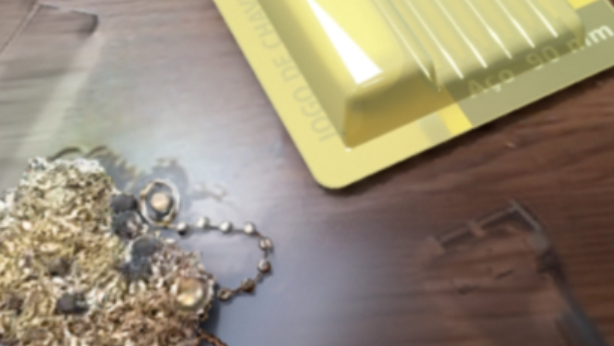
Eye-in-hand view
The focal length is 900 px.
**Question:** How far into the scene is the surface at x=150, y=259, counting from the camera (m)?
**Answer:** Looking through the camera, the surface at x=150, y=259 is about 0.188 m away.

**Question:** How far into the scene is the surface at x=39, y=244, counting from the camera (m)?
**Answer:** Looking through the camera, the surface at x=39, y=244 is about 0.188 m away.

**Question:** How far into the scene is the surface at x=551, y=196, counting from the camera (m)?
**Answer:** Looking through the camera, the surface at x=551, y=196 is about 0.199 m away.

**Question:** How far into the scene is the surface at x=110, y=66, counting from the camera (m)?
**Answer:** Looking through the camera, the surface at x=110, y=66 is about 0.223 m away.

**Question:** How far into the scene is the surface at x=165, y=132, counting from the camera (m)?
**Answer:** Looking through the camera, the surface at x=165, y=132 is about 0.212 m away.

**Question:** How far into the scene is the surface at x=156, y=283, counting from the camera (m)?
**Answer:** Looking through the camera, the surface at x=156, y=283 is about 0.184 m away.

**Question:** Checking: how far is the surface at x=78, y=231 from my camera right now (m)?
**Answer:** As far as I can tell, the surface at x=78, y=231 is 0.190 m from the camera.

